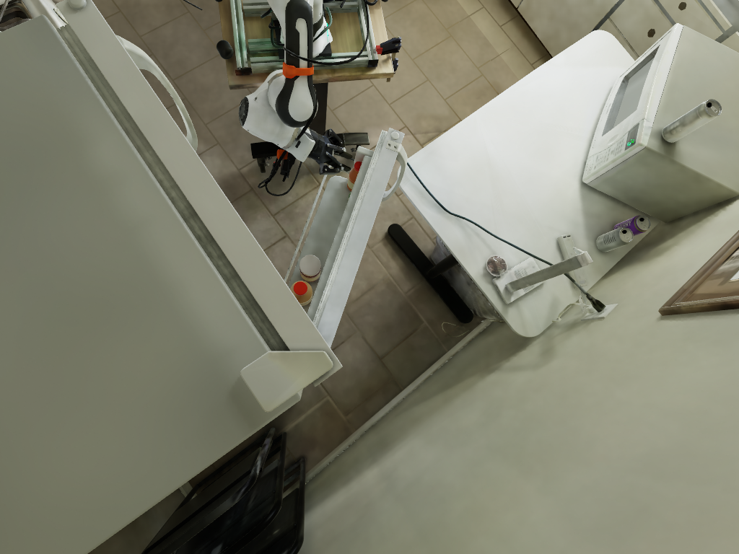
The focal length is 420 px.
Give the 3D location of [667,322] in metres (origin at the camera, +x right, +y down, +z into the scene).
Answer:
(0.708, 0.109, 0.994)

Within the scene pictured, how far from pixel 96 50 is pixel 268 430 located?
1.729 metres

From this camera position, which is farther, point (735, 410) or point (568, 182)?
point (568, 182)

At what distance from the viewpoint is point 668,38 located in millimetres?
1440

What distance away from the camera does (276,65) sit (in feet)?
4.935

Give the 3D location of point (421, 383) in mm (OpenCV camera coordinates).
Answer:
(255, 520, 2040)

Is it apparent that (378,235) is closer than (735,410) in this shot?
No

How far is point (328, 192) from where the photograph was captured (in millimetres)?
1428

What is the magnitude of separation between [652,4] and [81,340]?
2520 millimetres

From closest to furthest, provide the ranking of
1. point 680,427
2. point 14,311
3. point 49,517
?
point 49,517, point 14,311, point 680,427

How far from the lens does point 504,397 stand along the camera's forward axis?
1252mm

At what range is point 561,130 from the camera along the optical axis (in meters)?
1.663

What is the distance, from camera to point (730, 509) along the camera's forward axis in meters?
0.516

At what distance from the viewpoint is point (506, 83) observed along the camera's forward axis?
8.235ft

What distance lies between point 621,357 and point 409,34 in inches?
87.88

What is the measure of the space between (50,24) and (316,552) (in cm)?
135.3

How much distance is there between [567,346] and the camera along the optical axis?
4.134 feet
